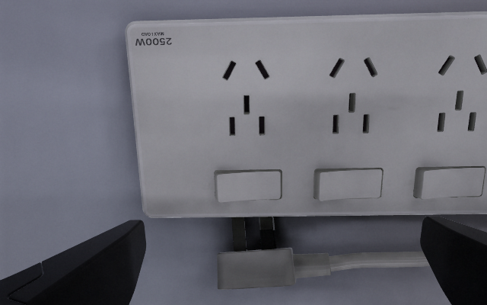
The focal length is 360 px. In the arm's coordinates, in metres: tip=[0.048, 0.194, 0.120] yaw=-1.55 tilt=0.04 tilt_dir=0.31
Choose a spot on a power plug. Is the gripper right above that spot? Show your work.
Power plug: at (271, 260)
Spot straight below the gripper: (273, 186)
Error right in the picture ≈ -0.002 m
Error up in the picture ≈ -0.031 m
Picture right, in the arm's axes = (cos(yaw), sin(yaw)) = (cos(-1.55), sin(-1.55)) = (0.021, -1.000)
Picture up, in the arm's axes = (-sin(yaw), cos(yaw)) = (1.000, 0.021)
Move = error right * picture right + error up * picture up = -0.002 * (0.021, -1.000) + (-0.031) * (1.000, 0.021) = (-0.031, 0.001) m
New position = tip + move = (0.048, 0.194) + (-0.031, 0.001) = (0.017, 0.195) m
Length of the move = sqrt((-0.031)^2 + 0.001^2) = 0.031 m
Lined up (within 0.02 m)? 0.031 >= 0.02, so no
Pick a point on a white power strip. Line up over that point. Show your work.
White power strip: at (421, 78)
Spot straight below the gripper: (273, 186)
Error right in the picture ≈ 0.060 m
Error up in the picture ≈ 0.046 m
Picture right, in the arm's axes = (cos(yaw), sin(yaw)) = (cos(-1.55), sin(-1.55)) = (0.021, -1.000)
Picture up, in the arm's axes = (-sin(yaw), cos(yaw)) = (1.000, 0.021)
Move = error right * picture right + error up * picture up = 0.060 * (0.021, -1.000) + 0.046 * (1.000, 0.021) = (0.047, -0.059) m
New position = tip + move = (0.048, 0.194) + (0.047, -0.059) = (0.095, 0.135) m
Length of the move = sqrt(0.047^2 + (-0.059)^2) = 0.075 m
Lined up to begin with (within 0.02 m)? 0.075 >= 0.02, so no
